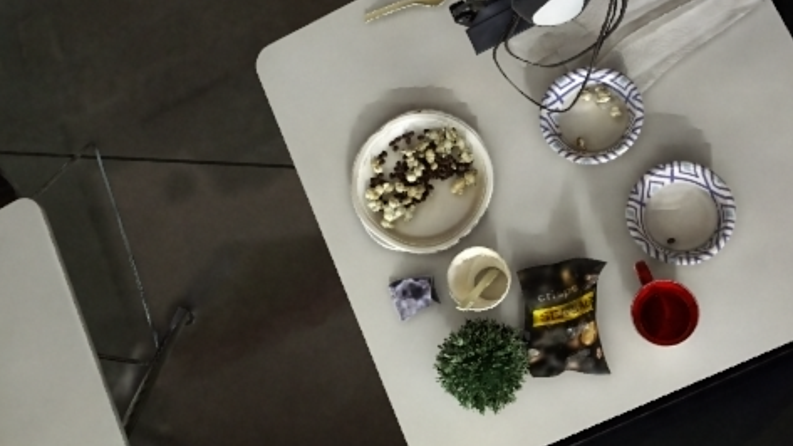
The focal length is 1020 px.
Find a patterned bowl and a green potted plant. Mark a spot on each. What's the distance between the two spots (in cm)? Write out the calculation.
Patterned bowl: at (599, 140), depth ≈ 152.4 cm
Green potted plant: at (470, 359), depth ≈ 141.3 cm
Gap across the image ≈ 37.1 cm
Depth gap = 152.4 − 141.3 = 11.1 cm
Straight-line distance = √(gap across the image² + depth gap²) = √(37.1² + 11.1²) = 38.7 cm
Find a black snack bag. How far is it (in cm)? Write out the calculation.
Pixel: (555, 292)
Opposite edges: (561, 261), (565, 370)
Span in pixels = √((565 − 561)² + (370 − 261)²) = 109 px
Actual span ≈ 15.7 cm
Depth = focal length × actual span ÷ span in pixels = 1020 × 15.7 ÷ 109 = 146.9 cm
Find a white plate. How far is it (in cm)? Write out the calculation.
Pixel: (451, 220)
Opposite edges: (421, 109), (421, 253)
Span in pixels = 253 − 109 = 144 px
Actual span ≈ 22.3 cm
Depth = focal length × actual span ÷ span in pixels = 1020 × 22.3 ÷ 144 = 158.0 cm
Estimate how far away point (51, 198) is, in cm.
257.2
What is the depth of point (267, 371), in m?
2.369
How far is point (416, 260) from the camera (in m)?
1.564
